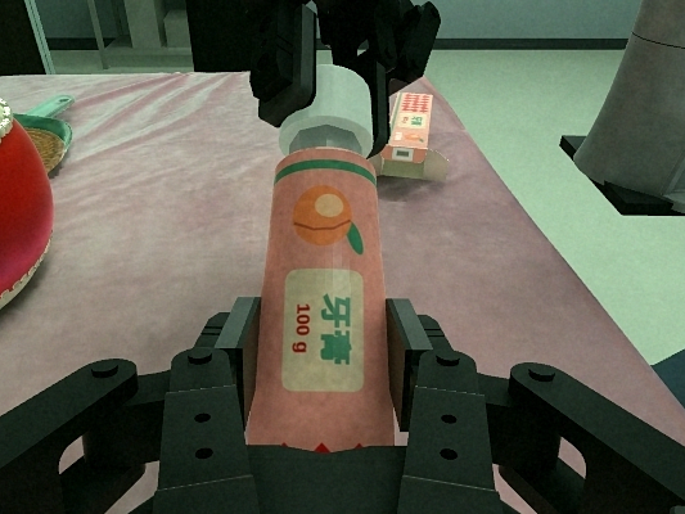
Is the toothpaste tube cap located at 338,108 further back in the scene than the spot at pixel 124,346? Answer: no
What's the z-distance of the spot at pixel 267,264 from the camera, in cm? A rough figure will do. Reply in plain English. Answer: I'd say 16 cm.
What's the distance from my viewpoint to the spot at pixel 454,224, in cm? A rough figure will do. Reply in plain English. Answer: 49 cm or so.
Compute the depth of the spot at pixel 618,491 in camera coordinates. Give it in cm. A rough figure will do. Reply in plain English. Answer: The spot at pixel 618,491 sits about 8 cm away.
